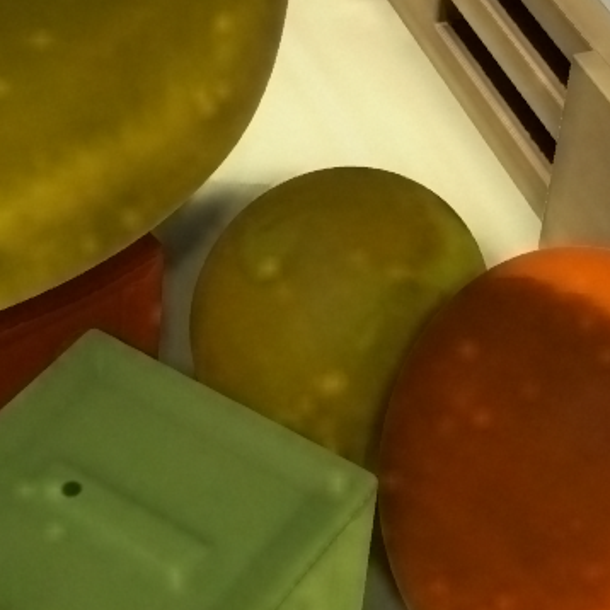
Please tell me the depth of the light green block at pixel 189,600 as seen from the camera. Use centimetres.
Answer: 20.2 cm
How far does the camera sit from the point at 517,179 (centimetres)?
Answer: 34.2 cm
How far does the camera sit from the point at 21,40 (centimetres)?
Answer: 17.7 cm
